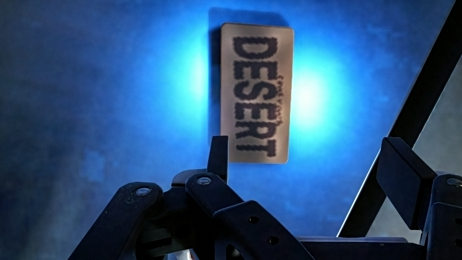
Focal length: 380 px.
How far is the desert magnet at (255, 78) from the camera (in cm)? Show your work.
Physical size ≈ 8.5 cm
Edges: (254, 163), (257, 24)
Apparent size = sqrt((257 - 254)^2 + (163 - 24)^2) = 139 px
Distance from the camera = focal length * physical size / apparent size = 380 * 8.5 / 139 = 23.2 cm
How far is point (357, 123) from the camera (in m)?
0.235
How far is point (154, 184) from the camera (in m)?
0.117
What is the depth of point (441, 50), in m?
0.239
